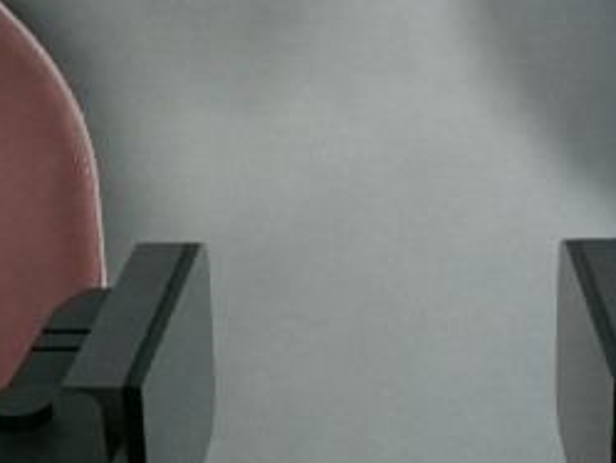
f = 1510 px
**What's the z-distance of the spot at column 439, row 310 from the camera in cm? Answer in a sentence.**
The depth is 26.2cm.

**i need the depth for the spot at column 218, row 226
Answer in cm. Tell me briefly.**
Maybe 26.4cm.

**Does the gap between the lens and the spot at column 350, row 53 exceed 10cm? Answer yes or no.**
yes

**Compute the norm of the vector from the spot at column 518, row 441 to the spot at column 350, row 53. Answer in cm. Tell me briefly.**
Looks like 7.5cm.

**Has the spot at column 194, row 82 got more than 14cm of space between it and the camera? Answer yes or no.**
yes

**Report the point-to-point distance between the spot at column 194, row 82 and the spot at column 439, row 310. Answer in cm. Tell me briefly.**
Roughly 5.8cm.

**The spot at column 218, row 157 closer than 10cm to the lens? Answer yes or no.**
no

